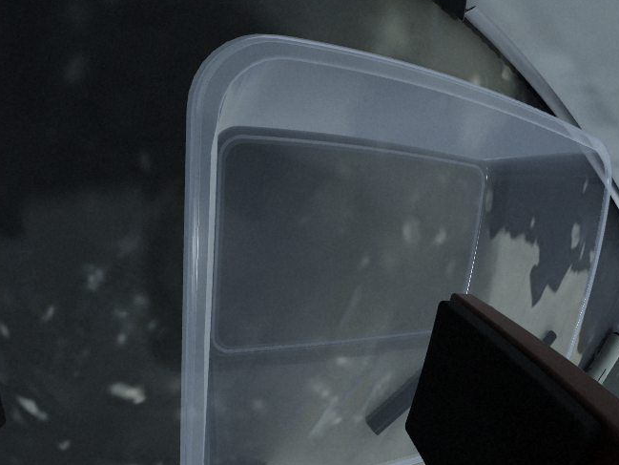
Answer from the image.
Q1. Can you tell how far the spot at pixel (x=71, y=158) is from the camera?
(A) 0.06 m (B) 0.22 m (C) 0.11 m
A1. C

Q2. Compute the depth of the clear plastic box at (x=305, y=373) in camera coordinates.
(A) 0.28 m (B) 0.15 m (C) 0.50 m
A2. B

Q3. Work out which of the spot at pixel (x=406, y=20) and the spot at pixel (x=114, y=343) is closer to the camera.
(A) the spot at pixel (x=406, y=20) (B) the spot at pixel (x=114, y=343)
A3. B

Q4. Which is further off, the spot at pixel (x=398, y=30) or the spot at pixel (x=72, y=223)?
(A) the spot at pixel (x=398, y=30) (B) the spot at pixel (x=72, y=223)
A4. A

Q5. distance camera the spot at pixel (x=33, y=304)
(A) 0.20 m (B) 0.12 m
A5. B

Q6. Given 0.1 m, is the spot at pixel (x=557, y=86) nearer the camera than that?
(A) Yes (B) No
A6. B

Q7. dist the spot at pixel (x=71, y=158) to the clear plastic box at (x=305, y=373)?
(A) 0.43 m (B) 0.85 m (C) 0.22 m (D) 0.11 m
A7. D

